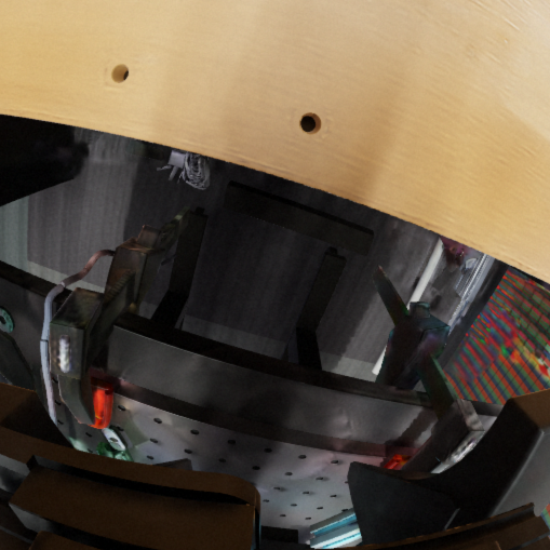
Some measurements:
Input: Which is at a greater distance from the camera, point (x=255, y=466) or point (x=545, y=323)?
Output: point (x=545, y=323)
Input: Which is at a greater distance from the camera, point (x=22, y=122) or point (x=300, y=38)?
Output: point (x=22, y=122)
Input: Which is at a greater distance from the camera, point (x=84, y=58) or point (x=357, y=531)?
Output: point (x=357, y=531)
Input: Depth of point (x=338, y=202) from the viewer?
Output: 99.5 centimeters
Input: If you stretched a string from point (x=22, y=122) straight to point (x=545, y=323), how long would it be?
Output: 149.0 centimeters
